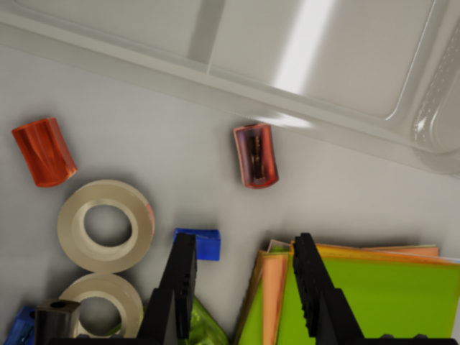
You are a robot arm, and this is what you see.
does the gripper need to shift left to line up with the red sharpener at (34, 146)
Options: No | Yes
Yes
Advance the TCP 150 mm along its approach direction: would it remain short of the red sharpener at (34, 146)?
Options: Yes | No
No
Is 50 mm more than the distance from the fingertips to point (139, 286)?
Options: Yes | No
No
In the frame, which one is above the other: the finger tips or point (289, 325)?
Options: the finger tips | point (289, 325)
the finger tips
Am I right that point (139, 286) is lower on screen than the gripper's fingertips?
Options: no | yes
yes
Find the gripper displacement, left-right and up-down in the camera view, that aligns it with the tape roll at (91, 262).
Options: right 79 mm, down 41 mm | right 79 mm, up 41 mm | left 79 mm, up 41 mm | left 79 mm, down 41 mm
left 79 mm, down 41 mm
